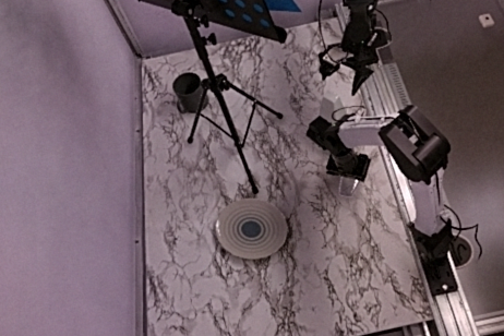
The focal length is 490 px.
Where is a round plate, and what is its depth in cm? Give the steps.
Pixel: (246, 226)
Edges: (214, 229), (286, 229)
Apparent size = 286 - 214 = 72 px
True size ≈ 20.1 cm
Distance = focal length × true size / apparent size = 490 × 20.1 / 72 = 136.8 cm
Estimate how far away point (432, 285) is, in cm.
120.8
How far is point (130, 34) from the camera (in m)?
1.672
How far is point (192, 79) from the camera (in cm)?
156.5
